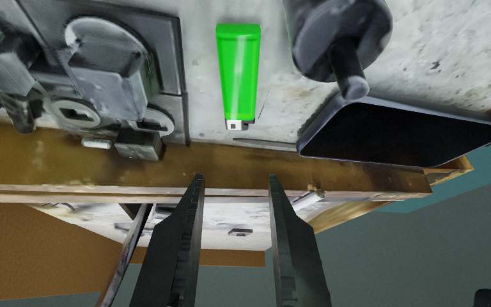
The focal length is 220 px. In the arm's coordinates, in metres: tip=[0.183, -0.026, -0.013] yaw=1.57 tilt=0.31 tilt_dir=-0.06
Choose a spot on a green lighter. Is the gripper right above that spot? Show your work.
Green lighter: at (247, 38)
Spot straight below the gripper: (240, 97)
Error right in the image ≈ 0.005 m
Error up in the image ≈ 0.040 m
Image right, in the arm's axes = (cos(yaw), sin(yaw)) = (cos(1.57), sin(1.57)) = (0.001, 1.000)
Image up, in the arm's axes = (-sin(yaw), cos(yaw)) = (-1.000, 0.001)
Move = error right × image right + error up × image up = 0.005 × (0.001, 1.000) + 0.040 × (-1.000, 0.001) = (-0.040, 0.005) m
New position = tip + move = (0.183, -0.026) + (-0.040, 0.005) = (0.143, -0.021) m
Distance to move = √((-0.040)² + 0.005²) = 0.040 m
Lined up (within 0.02 m)? 0.040 ≥ 0.02, so no
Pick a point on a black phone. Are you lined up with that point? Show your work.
Black phone: at (445, 132)
Spot straight below the gripper: (240, 97)
Error right in the image ≈ 0.160 m
Error up in the image ≈ -0.037 m
Image right, in the arm's axes = (cos(yaw), sin(yaw)) = (cos(1.57), sin(1.57)) = (0.001, 1.000)
Image up, in the arm's axes = (-sin(yaw), cos(yaw)) = (-1.000, 0.001)
Move = error right × image right + error up × image up = 0.160 × (0.001, 1.000) + (-0.037) × (-1.000, 0.001) = (0.037, 0.160) m
New position = tip + move = (0.183, -0.026) + (0.037, 0.160) = (0.220, 0.134) m
Distance to move = √(0.037² + 0.160²) = 0.164 m
Lined up (within 0.02 m)? 0.164 ≥ 0.02, so no
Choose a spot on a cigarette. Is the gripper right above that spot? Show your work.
Cigarette: at (302, 201)
Spot straight below the gripper: (240, 97)
Error right in the image ≈ 0.059 m
Error up in the image ≈ -0.102 m
Image right, in the arm's axes = (cos(yaw), sin(yaw)) = (cos(1.57), sin(1.57)) = (0.001, 1.000)
Image up, in the arm's axes = (-sin(yaw), cos(yaw)) = (-1.000, 0.001)
Move = error right × image right + error up × image up = 0.059 × (0.001, 1.000) + (-0.102) × (-1.000, 0.001) = (0.102, 0.059) m
New position = tip + move = (0.183, -0.026) + (0.102, 0.059) = (0.285, 0.033) m
Distance to move = √(0.102² + 0.059²) = 0.118 m
Lined up (within 0.02 m)? 0.118 ≥ 0.02, so no
